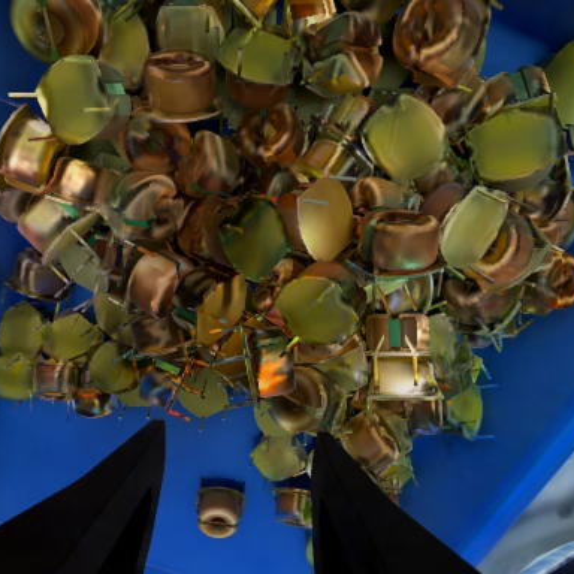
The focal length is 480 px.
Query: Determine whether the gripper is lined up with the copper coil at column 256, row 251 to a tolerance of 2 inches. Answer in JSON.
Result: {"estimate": true}
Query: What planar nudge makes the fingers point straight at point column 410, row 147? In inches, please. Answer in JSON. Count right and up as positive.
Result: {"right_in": 2.3, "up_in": 2.2}
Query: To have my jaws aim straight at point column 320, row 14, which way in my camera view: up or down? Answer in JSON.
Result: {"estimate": "up"}
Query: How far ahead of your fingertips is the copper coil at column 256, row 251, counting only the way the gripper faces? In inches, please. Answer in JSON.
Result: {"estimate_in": 3.0}
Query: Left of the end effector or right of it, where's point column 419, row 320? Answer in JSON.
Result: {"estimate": "right"}
